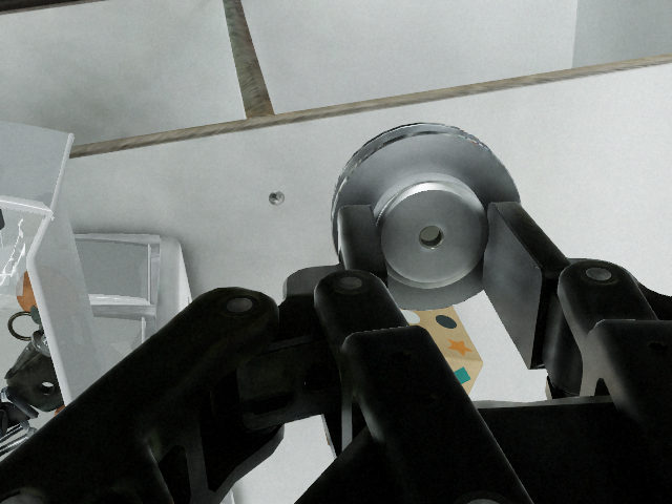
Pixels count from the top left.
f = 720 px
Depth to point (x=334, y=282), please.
It's 12.0 cm away.
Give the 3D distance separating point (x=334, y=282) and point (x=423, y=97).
Somewhere around 21.5 cm.
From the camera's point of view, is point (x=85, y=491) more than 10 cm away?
Nope.
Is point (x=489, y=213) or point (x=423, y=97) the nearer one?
I'd say point (x=489, y=213).
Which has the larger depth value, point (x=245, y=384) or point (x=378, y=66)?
Point (x=378, y=66) is more distant.
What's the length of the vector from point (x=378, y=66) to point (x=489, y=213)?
Somewhere around 47.8 cm.
